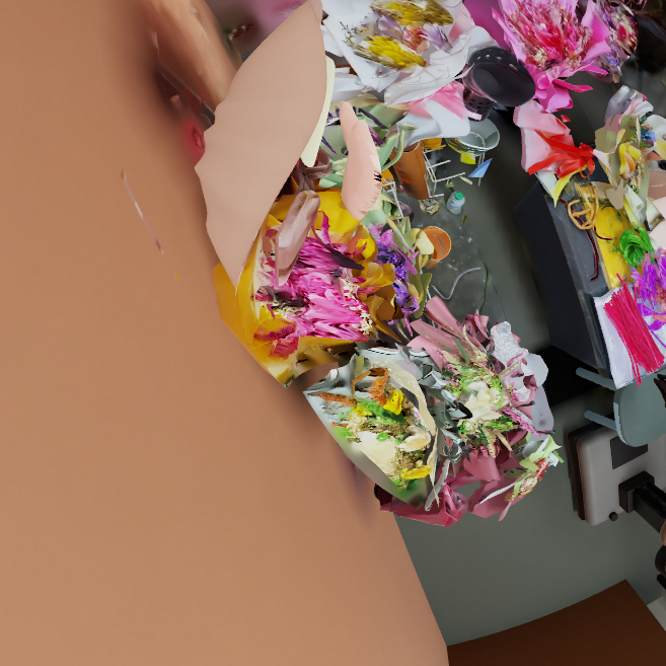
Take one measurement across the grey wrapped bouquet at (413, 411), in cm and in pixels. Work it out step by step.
Physical span ~ 23.8 cm
Edge pixels: (353, 463), (449, 381)
Apparent span = sqrt((449 - 353)**2 + (463 - 381)**2) = 126 px
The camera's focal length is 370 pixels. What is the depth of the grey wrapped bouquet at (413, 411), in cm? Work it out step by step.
Distance from the camera = focal length * physical span / apparent span = 370 * 23.8 / 126 = 69.9 cm
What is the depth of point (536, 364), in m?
1.20
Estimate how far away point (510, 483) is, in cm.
93.7
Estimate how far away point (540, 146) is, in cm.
84.8
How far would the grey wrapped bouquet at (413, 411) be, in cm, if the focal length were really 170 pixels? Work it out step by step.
Distance from the camera = focal length * physical span / apparent span = 170 * 23.8 / 126 = 32.1 cm
